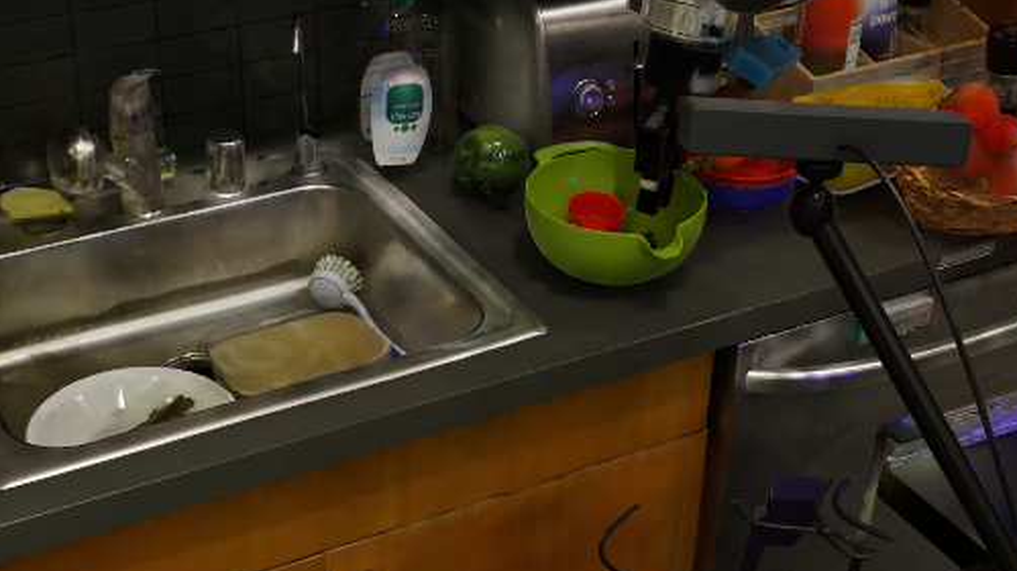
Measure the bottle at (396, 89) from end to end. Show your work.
Physical size: about 20.3 cm
Edges: (388, 179), (404, 6)
Size in pixels = sqrt((404 - 388)^2 + (179 - 6)^2) = 174 px
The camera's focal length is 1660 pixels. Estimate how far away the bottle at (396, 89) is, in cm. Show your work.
Distance from the camera = focal length * physical size / size in pixels = 1660 * 20.3 / 174 = 193.7 cm
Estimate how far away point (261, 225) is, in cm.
188.7
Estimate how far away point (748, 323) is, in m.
1.677
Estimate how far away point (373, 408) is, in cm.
151.6
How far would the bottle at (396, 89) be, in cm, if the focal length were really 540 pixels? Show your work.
Distance from the camera = focal length * physical size / size in pixels = 540 * 20.3 / 174 = 63.0 cm
